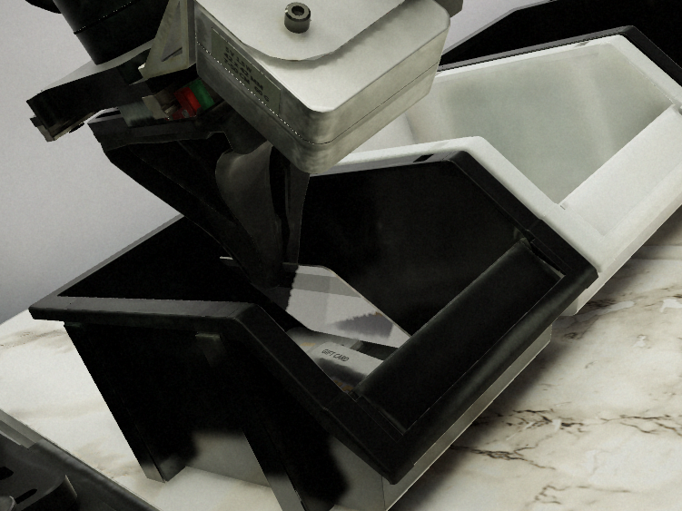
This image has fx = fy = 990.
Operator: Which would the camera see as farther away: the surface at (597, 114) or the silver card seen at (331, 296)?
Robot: surface at (597, 114)
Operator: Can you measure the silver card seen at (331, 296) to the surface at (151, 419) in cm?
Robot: 9.1
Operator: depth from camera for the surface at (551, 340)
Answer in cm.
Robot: 37.7
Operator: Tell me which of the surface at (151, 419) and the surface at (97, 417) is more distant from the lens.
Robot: surface at (97, 417)
